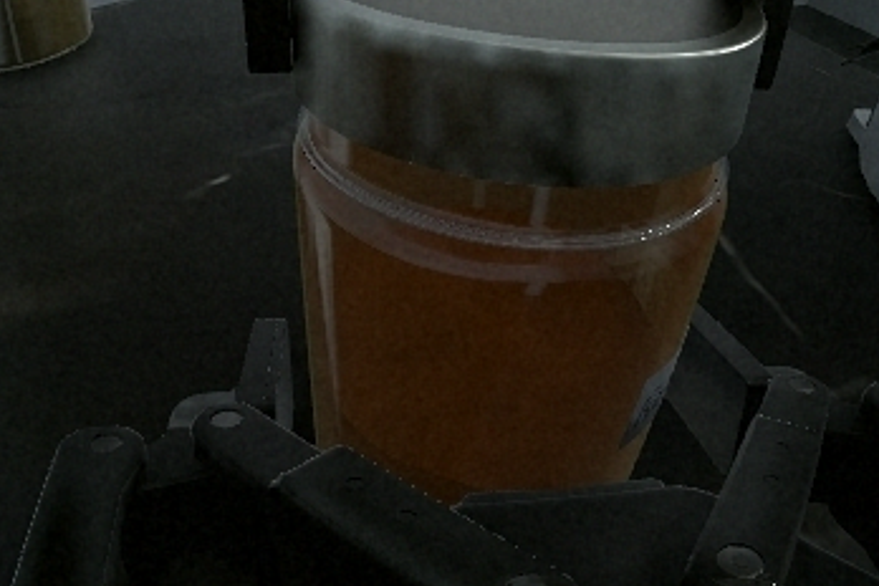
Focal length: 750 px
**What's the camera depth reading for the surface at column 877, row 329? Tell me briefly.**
Around 22.0 centimeters.

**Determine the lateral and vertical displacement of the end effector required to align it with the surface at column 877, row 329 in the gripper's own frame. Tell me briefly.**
16.0 centimeters right and 2.1 centimeters down, then it's aligned.

